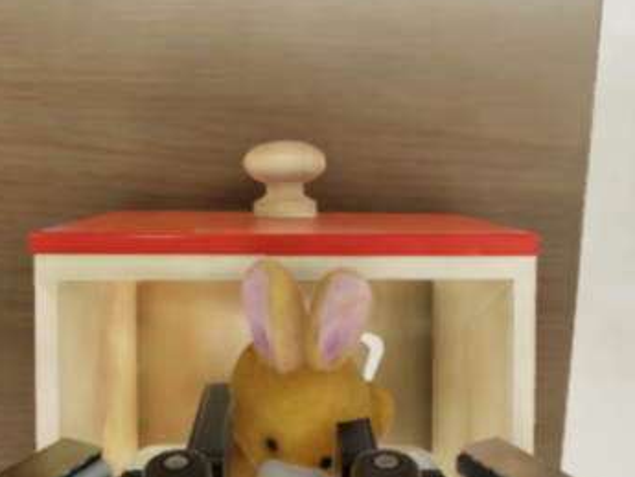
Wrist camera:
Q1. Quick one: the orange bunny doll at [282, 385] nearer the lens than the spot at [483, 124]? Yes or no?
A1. Yes

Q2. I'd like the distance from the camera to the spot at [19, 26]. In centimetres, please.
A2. It's 23.1 centimetres away.

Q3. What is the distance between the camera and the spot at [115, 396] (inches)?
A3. Close to 8.3 inches.

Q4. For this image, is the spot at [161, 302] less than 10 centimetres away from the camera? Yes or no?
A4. No

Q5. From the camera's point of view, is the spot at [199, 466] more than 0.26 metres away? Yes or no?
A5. No

